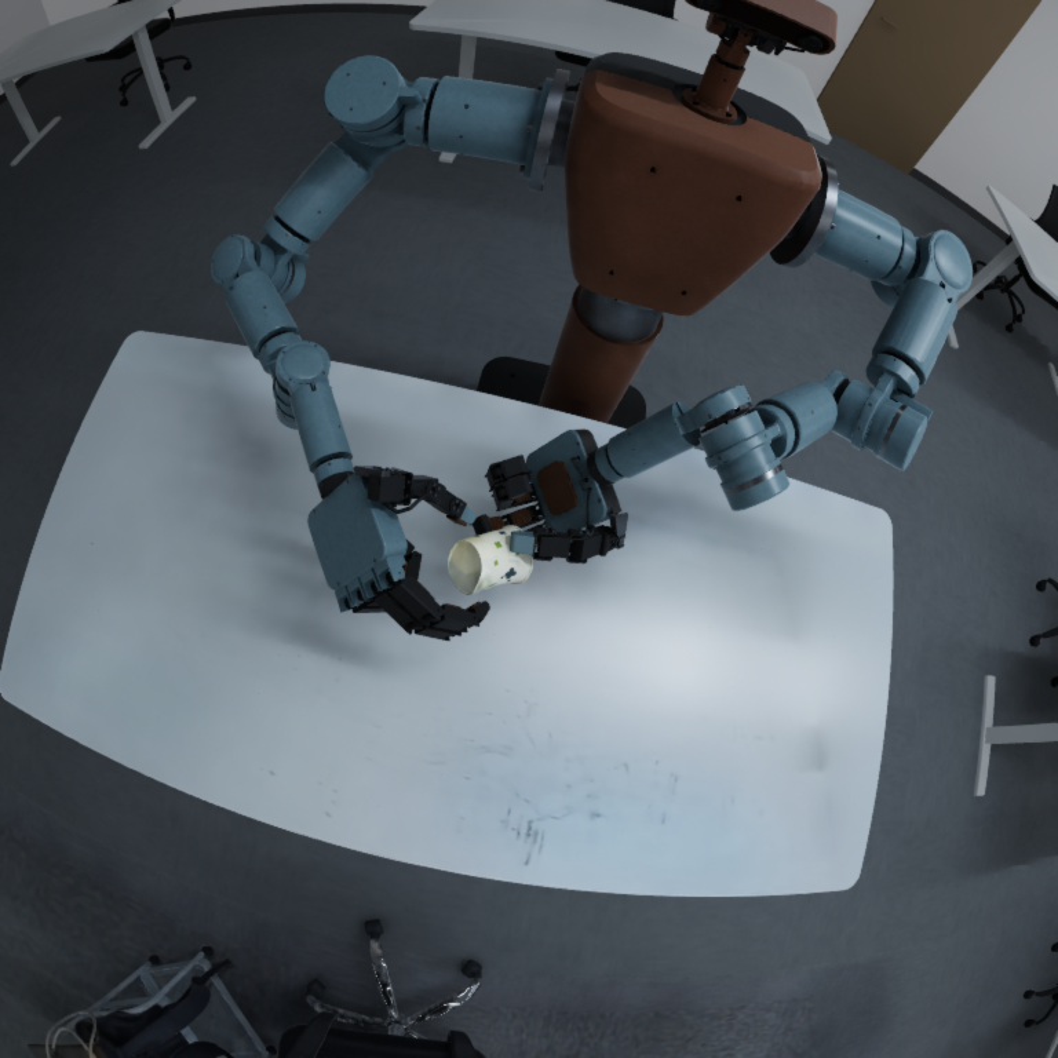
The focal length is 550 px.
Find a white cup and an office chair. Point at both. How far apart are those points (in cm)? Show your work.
White cup: pixel (474, 559), depth ≈ 56.9 cm
Office chair: pixel (353, 1043), depth ≈ 75.0 cm
Gap in the image plane ≈ 109.7 cm
Depth gap = 75.0 − 56.9 = 18.1 cm
Straight-line distance = √(gap in the image plane² + depth gap²) = √(109.7² + 18.1²) = 111.2 cm
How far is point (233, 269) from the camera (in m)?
0.597
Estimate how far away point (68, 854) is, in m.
1.093
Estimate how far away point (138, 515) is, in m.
0.756
